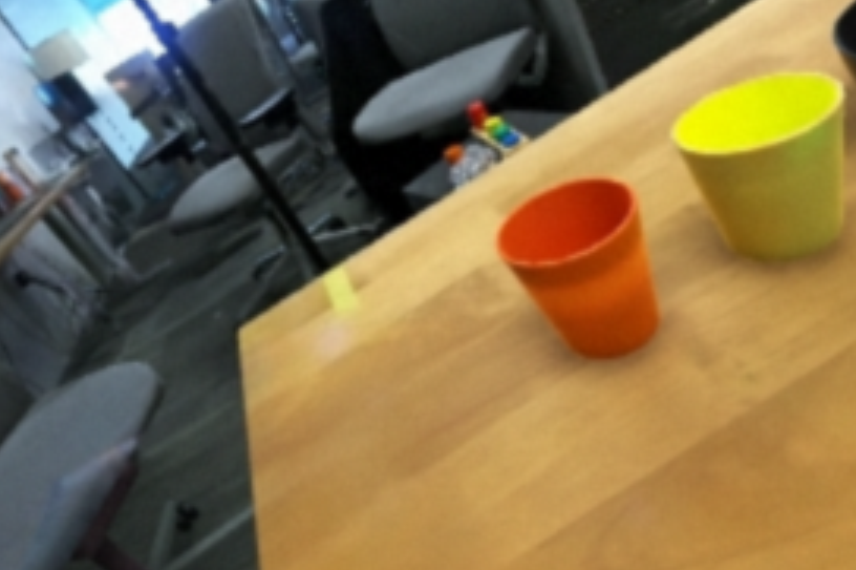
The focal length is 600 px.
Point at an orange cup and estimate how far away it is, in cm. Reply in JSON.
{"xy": [574, 275], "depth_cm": 30.0}
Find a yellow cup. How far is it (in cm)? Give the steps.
Position in the image: (775, 209)
Edge pixels: (756, 79), (756, 261)
Size in pixels = 261 - 79 = 182 px
True size ≈ 10.3 cm
Distance from the camera = focal length × true size / size in pixels = 600 × 10.3 / 182 = 34.0 cm
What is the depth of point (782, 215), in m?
0.311
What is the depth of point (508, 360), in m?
0.382
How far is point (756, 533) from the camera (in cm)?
23.5
